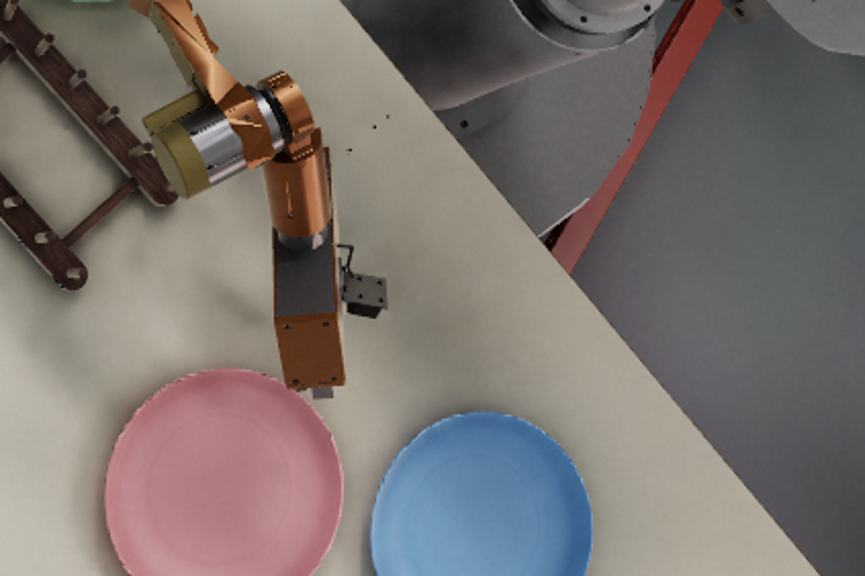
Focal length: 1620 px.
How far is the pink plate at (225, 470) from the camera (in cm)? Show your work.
Real size ~ 19.2 cm
Edge pixels: (104, 493), (343, 493)
Size in the image = 343 - 104 = 239 px
Distance = focal length * real size / size in the image = 1620 * 19.2 / 239 = 130.1 cm
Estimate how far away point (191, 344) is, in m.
1.319
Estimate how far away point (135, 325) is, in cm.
131.0
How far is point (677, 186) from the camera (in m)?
2.257
